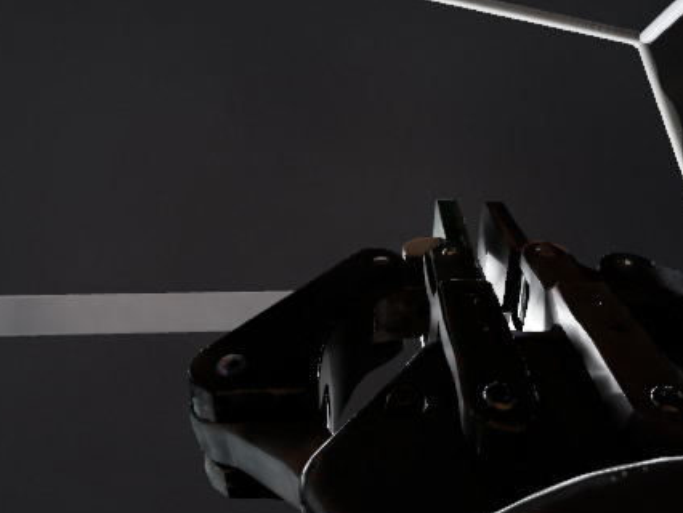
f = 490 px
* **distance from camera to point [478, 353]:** 8 cm.
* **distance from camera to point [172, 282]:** 189 cm.
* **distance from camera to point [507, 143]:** 189 cm.
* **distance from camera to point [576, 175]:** 188 cm.
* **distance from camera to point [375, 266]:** 12 cm.
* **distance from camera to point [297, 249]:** 189 cm.
